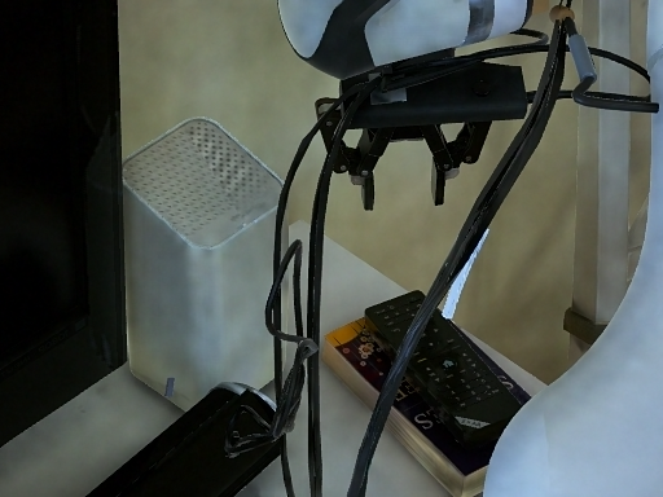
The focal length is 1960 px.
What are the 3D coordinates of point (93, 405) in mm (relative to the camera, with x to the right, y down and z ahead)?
(-192, 127, 1583)

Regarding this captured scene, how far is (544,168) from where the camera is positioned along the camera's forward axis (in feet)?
6.84

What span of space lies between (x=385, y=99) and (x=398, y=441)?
0.30 metres

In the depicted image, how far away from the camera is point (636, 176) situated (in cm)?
223.4

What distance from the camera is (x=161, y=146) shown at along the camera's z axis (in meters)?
1.50

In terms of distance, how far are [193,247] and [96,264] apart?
77mm

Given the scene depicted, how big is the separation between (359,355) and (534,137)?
77.2 cm

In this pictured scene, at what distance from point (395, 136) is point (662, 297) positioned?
752mm

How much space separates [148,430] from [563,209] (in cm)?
74.0

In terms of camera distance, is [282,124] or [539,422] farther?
[282,124]

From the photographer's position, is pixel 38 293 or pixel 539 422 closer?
pixel 539 422

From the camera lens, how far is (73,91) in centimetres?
135.0

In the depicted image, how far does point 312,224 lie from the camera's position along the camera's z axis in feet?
4.47

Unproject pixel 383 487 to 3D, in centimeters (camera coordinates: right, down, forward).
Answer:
(4.1, 18.6, 152.3)

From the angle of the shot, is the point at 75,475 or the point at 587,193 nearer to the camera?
the point at 75,475

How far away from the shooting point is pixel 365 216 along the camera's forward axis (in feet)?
6.22

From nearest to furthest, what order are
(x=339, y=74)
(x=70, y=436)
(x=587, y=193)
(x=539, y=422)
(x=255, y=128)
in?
(x=539, y=422)
(x=339, y=74)
(x=70, y=436)
(x=255, y=128)
(x=587, y=193)

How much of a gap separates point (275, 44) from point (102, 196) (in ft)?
0.99

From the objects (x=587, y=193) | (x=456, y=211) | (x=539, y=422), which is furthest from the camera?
(x=456, y=211)

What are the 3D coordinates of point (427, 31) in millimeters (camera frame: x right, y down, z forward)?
(65, -145, 1310)

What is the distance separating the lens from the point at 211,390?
1.50 m

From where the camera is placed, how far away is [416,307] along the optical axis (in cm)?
159.9

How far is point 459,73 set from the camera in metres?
1.43
